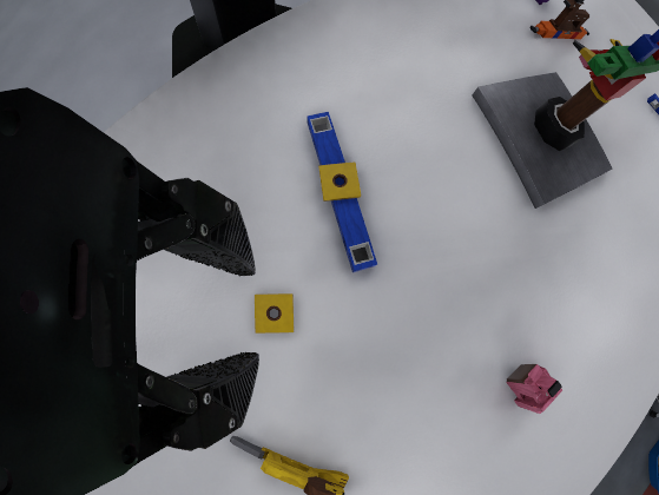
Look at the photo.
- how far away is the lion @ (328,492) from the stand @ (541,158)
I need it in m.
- About 0.323 meters
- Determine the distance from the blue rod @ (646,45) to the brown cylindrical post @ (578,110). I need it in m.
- About 0.100 meters
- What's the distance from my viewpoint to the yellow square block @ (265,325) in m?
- About 0.240 meters
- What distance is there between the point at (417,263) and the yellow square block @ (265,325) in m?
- About 0.123 meters
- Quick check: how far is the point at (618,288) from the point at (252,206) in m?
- About 0.360 meters
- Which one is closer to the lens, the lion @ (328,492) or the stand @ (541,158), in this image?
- The lion
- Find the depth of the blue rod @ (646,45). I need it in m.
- About 0.129 meters
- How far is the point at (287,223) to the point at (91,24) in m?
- About 1.830 meters
